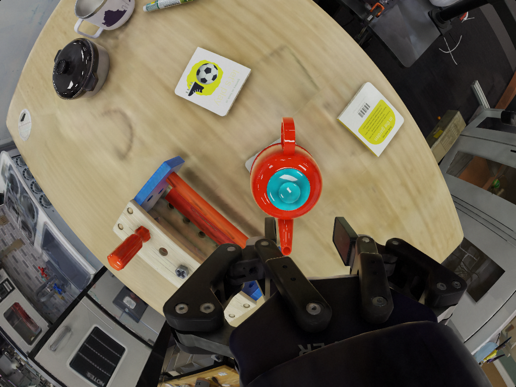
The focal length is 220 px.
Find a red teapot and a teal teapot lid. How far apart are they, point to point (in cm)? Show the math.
Red teapot: pixel (298, 157), depth ≈ 27.6 cm
Teal teapot lid: pixel (293, 181), depth ≈ 27.6 cm
Difference in the image plane ≈ 3.2 cm
Depth difference = 27.6 - 27.6 = 0.0 cm
Straight-line distance = √(difference in the image plane² + depth difference²) = √(3.2² + 0.0²) = 3.2 cm
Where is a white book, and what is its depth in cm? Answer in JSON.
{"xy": [363, 118], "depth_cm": 32.7}
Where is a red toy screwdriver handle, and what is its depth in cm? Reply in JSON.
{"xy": [129, 244], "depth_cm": 24.2}
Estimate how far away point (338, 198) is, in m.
0.39
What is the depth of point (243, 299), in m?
0.32
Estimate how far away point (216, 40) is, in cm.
30.9
